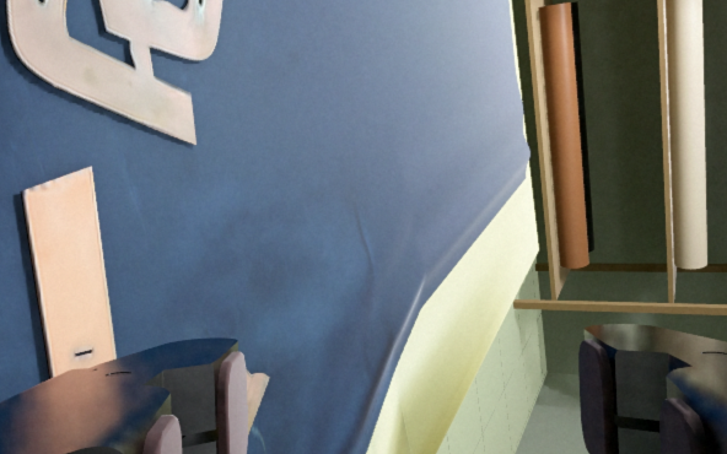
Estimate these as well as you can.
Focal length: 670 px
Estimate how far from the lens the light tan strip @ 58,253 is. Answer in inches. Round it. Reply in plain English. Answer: Maybe 10 in.
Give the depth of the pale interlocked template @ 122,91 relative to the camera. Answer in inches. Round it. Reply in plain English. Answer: 11 in.
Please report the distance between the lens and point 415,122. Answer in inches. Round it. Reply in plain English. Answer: Depth: 23 in.
